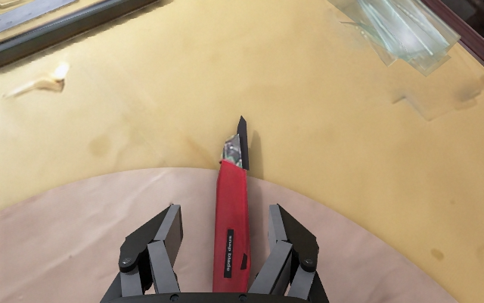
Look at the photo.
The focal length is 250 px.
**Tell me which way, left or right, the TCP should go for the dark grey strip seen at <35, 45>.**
Left

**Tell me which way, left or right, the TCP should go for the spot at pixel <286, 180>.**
Right

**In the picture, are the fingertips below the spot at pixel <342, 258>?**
No

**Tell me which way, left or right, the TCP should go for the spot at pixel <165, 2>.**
Left

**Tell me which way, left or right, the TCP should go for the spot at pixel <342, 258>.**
Right

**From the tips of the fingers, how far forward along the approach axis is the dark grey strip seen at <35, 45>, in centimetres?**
16.6 cm

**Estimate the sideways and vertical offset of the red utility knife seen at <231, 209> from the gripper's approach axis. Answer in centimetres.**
0.2 cm to the right and 2.0 cm down

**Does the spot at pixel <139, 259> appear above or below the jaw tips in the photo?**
Below

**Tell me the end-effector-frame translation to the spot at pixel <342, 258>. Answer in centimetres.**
10.3 cm to the right, 6.2 cm down and 2.6 cm forward

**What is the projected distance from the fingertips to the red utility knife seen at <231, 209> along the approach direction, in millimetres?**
42 mm

